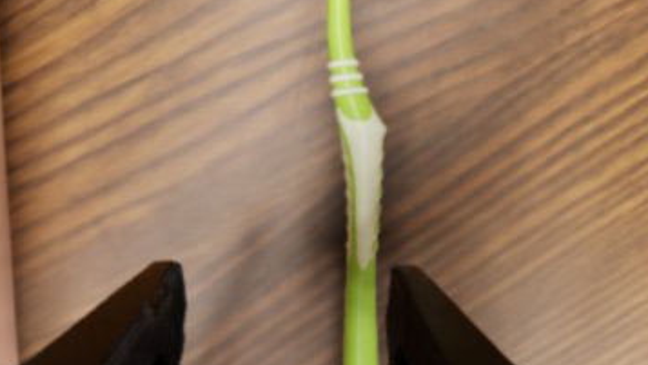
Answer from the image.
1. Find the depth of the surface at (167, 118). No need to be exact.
0.16 metres.
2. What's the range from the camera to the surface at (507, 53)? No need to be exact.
0.15 metres.
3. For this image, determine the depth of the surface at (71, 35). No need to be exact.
0.16 metres.
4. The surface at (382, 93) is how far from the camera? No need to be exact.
0.16 metres.
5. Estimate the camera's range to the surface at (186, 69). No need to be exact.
0.16 metres.
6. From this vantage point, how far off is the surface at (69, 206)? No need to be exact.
0.16 metres.
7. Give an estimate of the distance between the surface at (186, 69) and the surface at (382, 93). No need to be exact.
0.05 metres.
